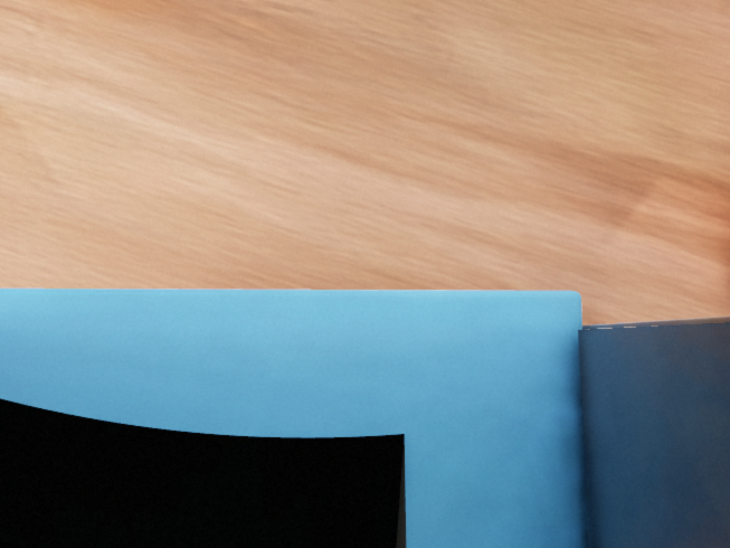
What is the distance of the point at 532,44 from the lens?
202 millimetres

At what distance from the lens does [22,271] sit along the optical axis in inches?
7.50

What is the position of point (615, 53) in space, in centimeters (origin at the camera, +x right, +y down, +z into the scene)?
(4.4, -3.9, 20.2)

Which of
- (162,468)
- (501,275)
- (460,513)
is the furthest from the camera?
(501,275)

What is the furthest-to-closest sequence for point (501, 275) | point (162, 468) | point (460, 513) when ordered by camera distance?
point (501, 275) > point (460, 513) > point (162, 468)

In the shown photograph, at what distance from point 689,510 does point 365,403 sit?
33 mm

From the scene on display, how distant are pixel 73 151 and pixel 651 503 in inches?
5.26

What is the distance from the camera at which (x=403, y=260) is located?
0.194m

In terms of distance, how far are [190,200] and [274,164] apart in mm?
16

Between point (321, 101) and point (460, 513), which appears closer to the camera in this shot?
point (460, 513)

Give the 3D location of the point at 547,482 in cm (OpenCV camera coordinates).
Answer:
(1.6, 1.9, 10.5)

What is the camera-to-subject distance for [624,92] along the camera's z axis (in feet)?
0.660

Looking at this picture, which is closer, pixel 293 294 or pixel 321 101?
pixel 293 294

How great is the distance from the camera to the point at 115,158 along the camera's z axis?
195 millimetres

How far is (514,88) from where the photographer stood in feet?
0.657

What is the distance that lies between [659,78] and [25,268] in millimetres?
114

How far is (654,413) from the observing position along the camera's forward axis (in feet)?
0.285

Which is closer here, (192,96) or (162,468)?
(162,468)

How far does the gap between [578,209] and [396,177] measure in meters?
0.031

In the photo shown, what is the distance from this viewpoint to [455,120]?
199 mm

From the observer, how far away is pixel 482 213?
0.644ft

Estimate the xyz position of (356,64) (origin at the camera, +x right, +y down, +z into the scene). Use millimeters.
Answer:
(-2, -37, 200)

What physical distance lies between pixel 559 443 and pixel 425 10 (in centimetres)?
11.5
